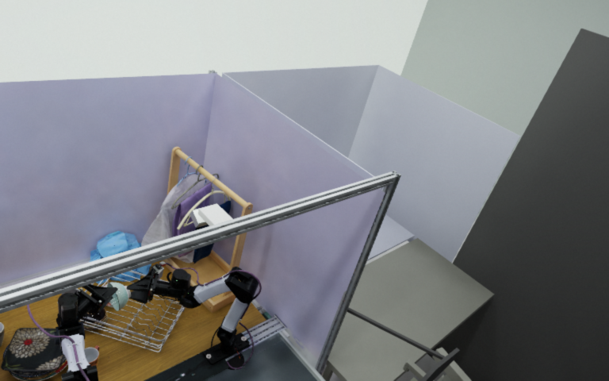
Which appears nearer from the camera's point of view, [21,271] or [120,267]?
[120,267]

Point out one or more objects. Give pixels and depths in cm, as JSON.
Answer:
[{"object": "white wire dish rack", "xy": [159, 340], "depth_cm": 178.7}]

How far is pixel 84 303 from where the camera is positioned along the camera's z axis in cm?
156.0

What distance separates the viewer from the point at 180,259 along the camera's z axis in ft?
7.557

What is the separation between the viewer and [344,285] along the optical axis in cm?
178.9

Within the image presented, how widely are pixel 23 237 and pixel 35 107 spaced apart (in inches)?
23.72

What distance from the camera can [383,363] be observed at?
2102 millimetres

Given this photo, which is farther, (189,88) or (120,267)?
(189,88)

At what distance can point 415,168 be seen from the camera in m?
2.950

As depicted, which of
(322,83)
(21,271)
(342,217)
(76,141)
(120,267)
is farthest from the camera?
(322,83)

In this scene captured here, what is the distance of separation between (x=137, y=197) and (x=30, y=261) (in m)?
0.532

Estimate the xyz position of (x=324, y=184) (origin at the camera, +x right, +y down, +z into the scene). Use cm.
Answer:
(7.9, -2.3, 175.1)

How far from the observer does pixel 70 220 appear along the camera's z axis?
2.033 meters

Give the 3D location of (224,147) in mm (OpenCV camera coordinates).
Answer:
(-394, -212, 2209)

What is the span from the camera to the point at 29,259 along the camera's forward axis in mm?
2001

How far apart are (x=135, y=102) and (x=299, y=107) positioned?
1.022 meters

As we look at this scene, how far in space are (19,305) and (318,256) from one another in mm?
1217

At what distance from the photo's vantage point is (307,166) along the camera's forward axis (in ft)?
5.910
